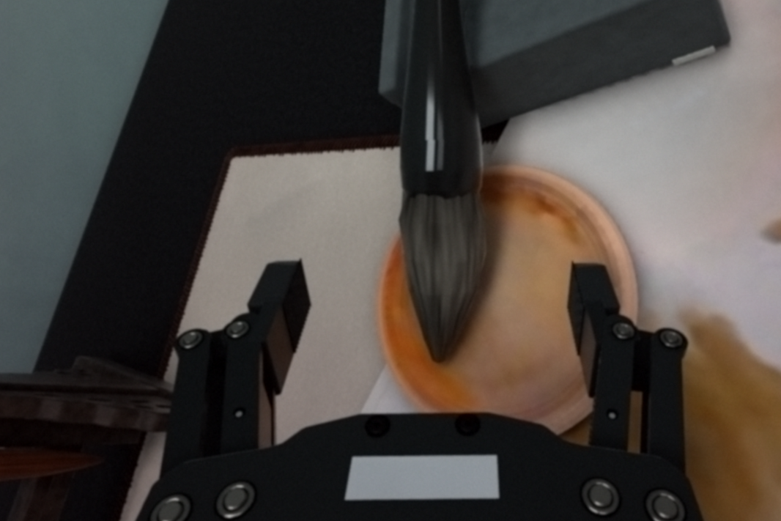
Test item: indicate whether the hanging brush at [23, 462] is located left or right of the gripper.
Left.
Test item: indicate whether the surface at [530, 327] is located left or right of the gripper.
Right.
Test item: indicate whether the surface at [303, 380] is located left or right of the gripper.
Left.
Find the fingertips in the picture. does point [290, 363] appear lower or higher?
Lower.
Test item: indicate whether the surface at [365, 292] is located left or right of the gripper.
Left.
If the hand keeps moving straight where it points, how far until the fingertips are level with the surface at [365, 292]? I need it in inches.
2.7 in.
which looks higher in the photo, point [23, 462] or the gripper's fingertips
The gripper's fingertips.
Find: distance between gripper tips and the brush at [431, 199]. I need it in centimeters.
3.9 cm.
